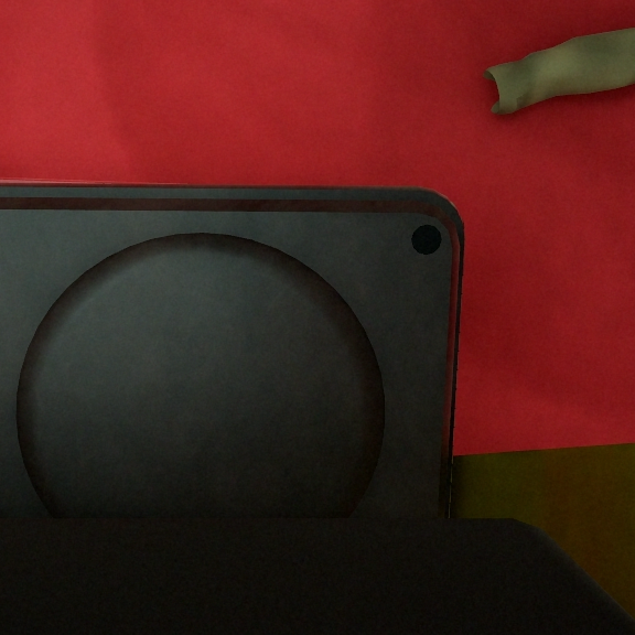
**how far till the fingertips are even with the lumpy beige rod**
37 mm

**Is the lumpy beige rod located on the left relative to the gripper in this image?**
no

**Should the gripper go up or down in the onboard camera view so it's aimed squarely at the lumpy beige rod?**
up

